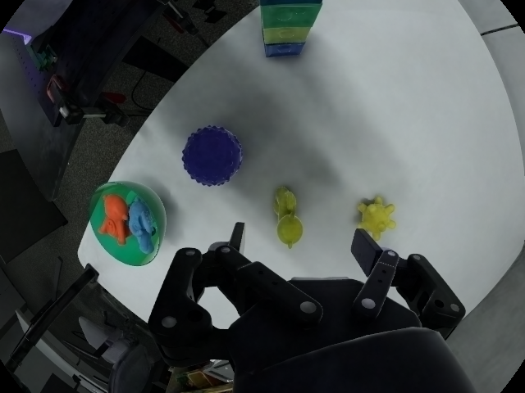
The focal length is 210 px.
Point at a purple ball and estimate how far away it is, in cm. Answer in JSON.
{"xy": [221, 155], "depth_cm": 25.4}
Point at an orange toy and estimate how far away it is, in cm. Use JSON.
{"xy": [116, 228], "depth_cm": 30.2}
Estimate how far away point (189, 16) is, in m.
0.21
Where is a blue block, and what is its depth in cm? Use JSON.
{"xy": [284, 50], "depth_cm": 25.4}
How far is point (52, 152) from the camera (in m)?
0.23
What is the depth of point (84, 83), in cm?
19.5
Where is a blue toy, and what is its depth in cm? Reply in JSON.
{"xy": [141, 220], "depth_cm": 27.3}
